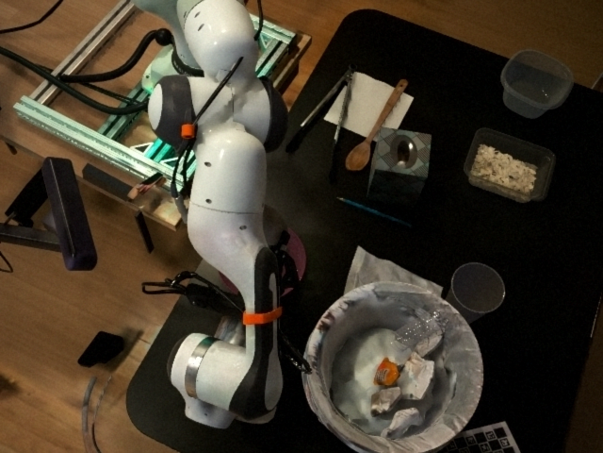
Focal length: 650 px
distance from camera to the tall grey cup seen at (467, 286)	1.29 m
measured depth of the patterned tissue box seen at (392, 150)	1.38 m
the tall grey cup seen at (467, 286) / the patterned tissue box seen at (392, 150) distance	0.32 m
shallower of the spot at (382, 358) and the empty translucent plastic container seen at (538, 78)	the spot at (382, 358)
the wooden spoon seen at (359, 161) distance from viewpoint	1.51 m
the flat white napkin seen at (363, 117) z-depth	1.57 m
